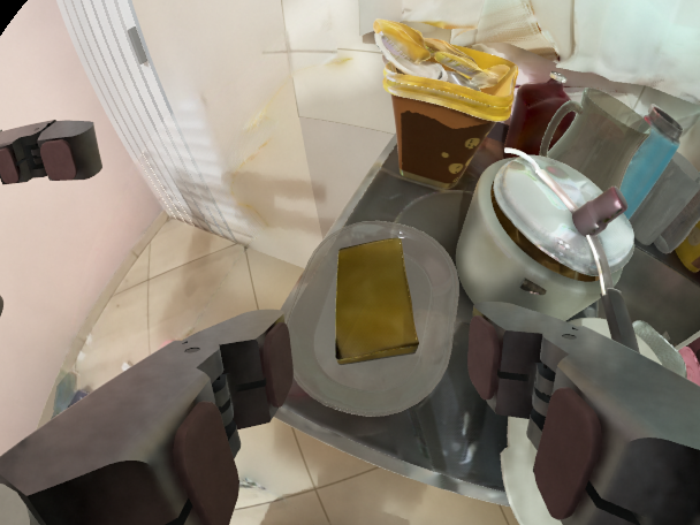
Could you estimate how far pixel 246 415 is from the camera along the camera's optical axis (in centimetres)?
9.5

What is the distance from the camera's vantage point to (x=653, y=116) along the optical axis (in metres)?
0.219

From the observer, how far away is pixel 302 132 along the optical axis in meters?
0.714

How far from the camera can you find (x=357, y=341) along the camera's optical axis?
27.5 centimetres

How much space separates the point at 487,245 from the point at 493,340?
0.172 m

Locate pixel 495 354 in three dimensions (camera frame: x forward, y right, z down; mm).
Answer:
(94, 50, 31)

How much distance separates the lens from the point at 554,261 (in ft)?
0.886

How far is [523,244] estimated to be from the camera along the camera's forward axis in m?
0.287

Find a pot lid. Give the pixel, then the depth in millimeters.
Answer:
(554, 196), 228 millimeters

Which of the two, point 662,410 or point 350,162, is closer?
point 662,410

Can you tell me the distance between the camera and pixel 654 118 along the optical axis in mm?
217

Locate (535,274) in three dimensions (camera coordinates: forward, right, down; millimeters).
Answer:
(213, 147, 7)

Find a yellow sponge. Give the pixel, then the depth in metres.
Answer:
(378, 305), 0.289 metres

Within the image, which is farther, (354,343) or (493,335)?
(354,343)

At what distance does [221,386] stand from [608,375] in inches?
4.05

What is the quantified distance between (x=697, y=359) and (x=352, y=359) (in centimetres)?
65.9

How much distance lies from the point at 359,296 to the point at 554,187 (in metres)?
0.212

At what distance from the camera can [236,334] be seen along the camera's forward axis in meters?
0.102

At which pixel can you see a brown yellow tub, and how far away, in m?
(439,138), 0.346 m

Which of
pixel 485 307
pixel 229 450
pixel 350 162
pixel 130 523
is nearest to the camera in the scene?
pixel 130 523
